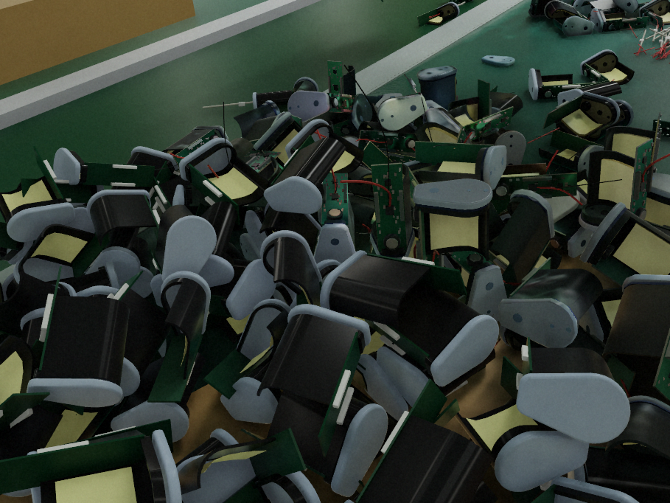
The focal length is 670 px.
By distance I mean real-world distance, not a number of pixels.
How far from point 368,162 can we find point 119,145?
318mm

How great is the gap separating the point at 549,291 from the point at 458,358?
0.062 meters

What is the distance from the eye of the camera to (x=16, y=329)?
0.334m

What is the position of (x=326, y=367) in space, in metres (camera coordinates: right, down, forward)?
(-0.003, 0.045, 0.261)

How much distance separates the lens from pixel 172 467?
0.219 meters

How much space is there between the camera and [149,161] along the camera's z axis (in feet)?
1.551

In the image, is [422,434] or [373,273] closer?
[422,434]

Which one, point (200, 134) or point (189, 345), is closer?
point (189, 345)

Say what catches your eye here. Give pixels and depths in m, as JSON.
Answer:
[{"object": "component", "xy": [452, 203], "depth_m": 0.302}]

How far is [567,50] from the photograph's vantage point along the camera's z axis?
0.726m

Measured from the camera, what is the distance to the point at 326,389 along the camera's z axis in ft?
0.837

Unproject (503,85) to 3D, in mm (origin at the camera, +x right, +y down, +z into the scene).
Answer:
(166, -163, 655)

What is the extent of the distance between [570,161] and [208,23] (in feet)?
2.234

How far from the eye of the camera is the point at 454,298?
0.293 metres

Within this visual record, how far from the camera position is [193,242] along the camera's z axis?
12.77 inches

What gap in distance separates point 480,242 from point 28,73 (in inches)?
28.82

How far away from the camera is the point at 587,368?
0.779 ft

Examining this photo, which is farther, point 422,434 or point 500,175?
point 500,175
